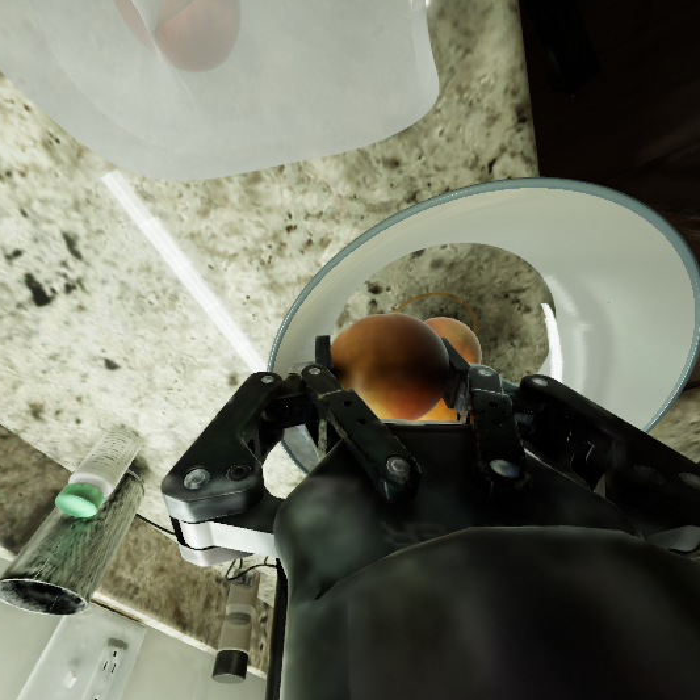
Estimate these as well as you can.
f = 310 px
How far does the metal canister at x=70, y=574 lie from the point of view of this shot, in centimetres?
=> The camera is 27.5 centimetres from the metal canister at x=70, y=574.
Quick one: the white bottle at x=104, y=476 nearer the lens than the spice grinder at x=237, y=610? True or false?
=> True
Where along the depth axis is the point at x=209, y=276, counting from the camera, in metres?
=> Somewhere near 0.265 metres.
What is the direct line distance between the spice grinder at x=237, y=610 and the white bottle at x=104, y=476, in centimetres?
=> Around 37.6 centimetres.
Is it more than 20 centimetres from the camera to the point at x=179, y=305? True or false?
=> True
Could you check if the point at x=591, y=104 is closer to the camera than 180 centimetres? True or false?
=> True
